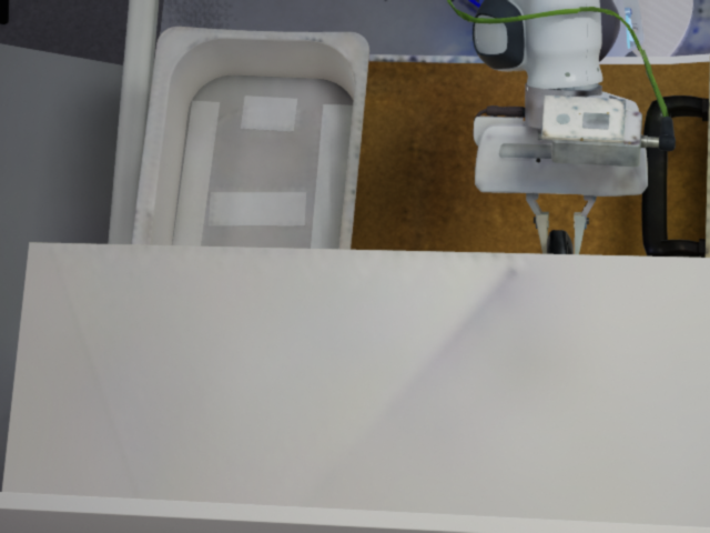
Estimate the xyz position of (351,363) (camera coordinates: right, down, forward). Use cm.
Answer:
(-0.4, 10.6, 288.5)

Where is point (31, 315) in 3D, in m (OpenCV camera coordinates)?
(-0.361, 0.055, 2.952)

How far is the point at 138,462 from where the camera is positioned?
2.885 m

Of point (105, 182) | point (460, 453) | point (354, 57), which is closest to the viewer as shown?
point (460, 453)

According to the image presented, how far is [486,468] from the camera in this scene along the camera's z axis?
9.285 ft

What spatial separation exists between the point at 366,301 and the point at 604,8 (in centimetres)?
48.0

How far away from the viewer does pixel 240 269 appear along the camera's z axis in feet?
9.631

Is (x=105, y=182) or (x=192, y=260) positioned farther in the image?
(x=105, y=182)

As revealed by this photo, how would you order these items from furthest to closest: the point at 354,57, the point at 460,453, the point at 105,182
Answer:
the point at 105,182, the point at 354,57, the point at 460,453

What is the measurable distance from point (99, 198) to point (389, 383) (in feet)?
3.600

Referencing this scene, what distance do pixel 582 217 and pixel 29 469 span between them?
2.280ft

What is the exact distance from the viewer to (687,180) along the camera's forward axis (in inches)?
140.25

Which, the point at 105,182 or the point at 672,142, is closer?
the point at 672,142

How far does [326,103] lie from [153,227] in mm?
313

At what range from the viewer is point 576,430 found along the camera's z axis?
2829 millimetres

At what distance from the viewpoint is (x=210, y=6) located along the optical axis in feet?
12.915

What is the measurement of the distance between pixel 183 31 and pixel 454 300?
0.872 m

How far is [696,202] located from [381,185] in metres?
0.428

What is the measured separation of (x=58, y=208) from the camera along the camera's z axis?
3867 mm

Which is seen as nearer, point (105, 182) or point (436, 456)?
point (436, 456)

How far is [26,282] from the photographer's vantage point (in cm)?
296.5

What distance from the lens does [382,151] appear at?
11.900ft

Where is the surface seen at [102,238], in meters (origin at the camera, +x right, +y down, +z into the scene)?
(-0.367, -0.041, 3.844)
